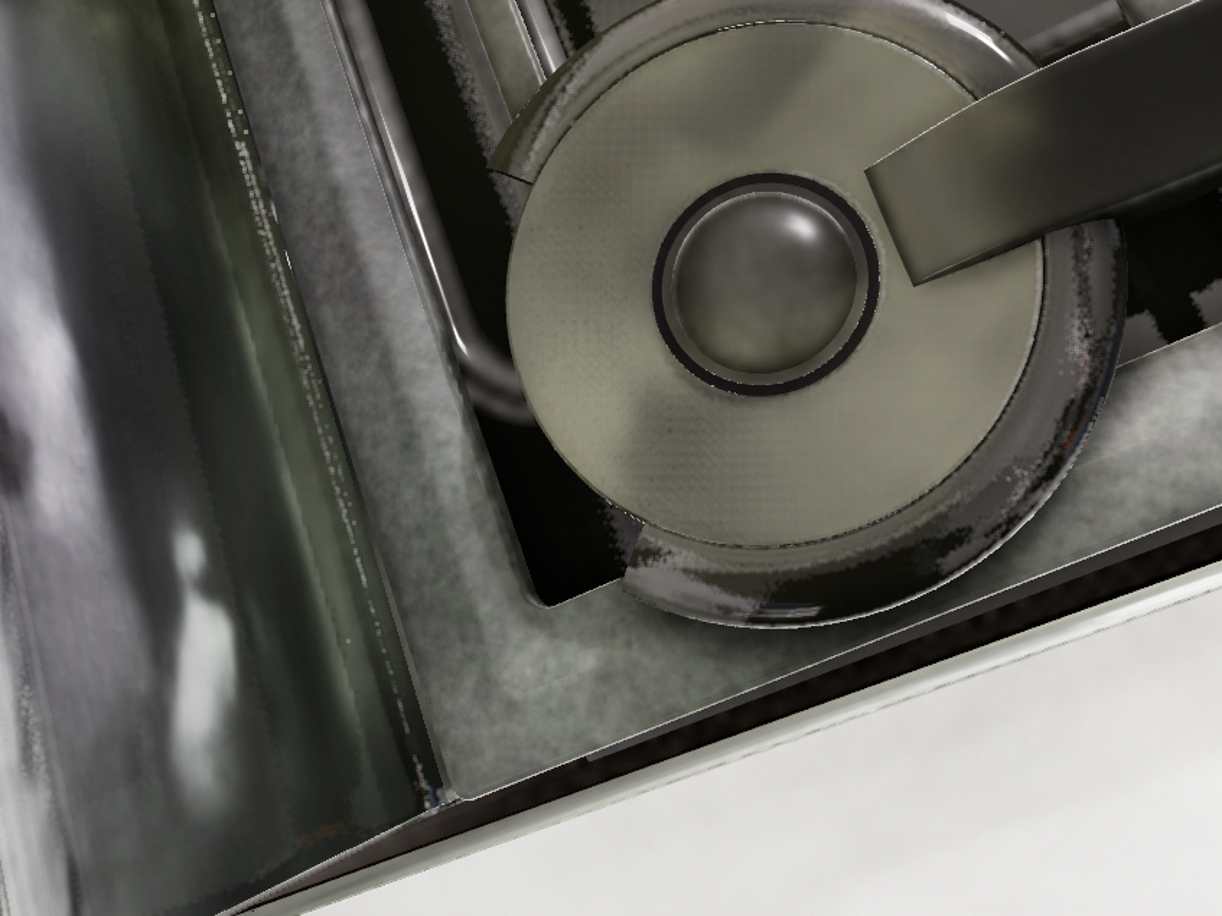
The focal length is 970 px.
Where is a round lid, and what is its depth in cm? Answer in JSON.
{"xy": [863, 404], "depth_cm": 14.8}
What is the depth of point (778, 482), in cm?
14.8
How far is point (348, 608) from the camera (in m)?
0.195
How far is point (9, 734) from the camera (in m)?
0.120
